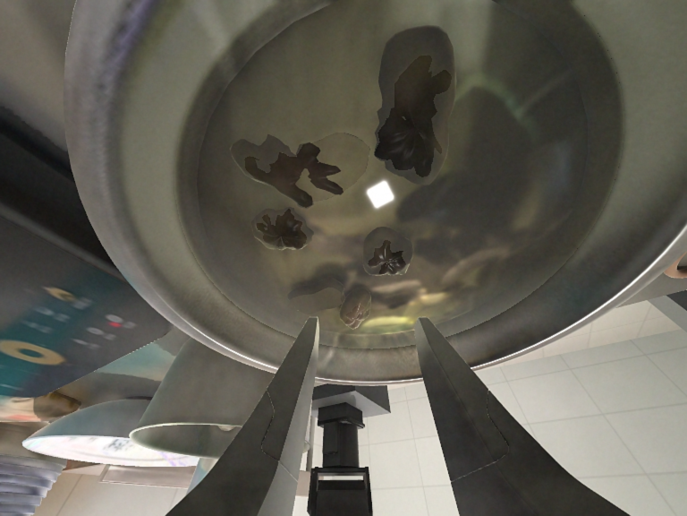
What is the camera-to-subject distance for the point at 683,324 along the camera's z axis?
0.998m

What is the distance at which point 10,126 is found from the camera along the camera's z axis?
11.6 centimetres

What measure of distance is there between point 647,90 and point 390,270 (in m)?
0.103

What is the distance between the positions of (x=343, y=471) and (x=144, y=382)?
32.4 cm

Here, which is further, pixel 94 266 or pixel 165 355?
pixel 165 355

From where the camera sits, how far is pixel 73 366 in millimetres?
193

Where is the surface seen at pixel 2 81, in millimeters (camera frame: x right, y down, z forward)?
(-154, -80, 104)

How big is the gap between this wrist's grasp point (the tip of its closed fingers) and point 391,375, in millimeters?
94

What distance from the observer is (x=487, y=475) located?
61mm

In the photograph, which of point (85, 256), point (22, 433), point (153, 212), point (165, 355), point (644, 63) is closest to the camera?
point (644, 63)

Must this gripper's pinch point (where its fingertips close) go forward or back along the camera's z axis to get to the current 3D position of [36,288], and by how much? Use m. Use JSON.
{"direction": "forward", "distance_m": 0.021}

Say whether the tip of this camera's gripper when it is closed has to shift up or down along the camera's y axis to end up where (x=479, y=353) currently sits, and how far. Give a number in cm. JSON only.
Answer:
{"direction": "down", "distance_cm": 3.5}

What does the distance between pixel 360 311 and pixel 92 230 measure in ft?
0.506

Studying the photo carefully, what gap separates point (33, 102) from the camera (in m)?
0.109

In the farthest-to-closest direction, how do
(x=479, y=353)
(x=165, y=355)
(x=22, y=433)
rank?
(x=22, y=433)
(x=165, y=355)
(x=479, y=353)

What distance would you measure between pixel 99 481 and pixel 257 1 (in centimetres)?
122.7

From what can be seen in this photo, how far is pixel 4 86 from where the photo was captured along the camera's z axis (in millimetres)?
105

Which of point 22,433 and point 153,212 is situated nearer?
point 153,212

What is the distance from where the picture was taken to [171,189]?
9.3 cm

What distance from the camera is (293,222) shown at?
0.105m

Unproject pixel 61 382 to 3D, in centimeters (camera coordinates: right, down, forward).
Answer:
(-26.4, 11.7, 21.6)

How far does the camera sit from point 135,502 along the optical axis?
108.6 centimetres

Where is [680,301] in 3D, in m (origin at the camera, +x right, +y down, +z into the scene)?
(0.488, 0.063, 0.333)

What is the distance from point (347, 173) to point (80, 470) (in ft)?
5.280

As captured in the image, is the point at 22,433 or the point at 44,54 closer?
the point at 44,54

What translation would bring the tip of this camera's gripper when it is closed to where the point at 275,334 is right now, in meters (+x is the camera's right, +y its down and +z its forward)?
(-0.060, 0.025, 0.058)

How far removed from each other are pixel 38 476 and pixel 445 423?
26.97 inches
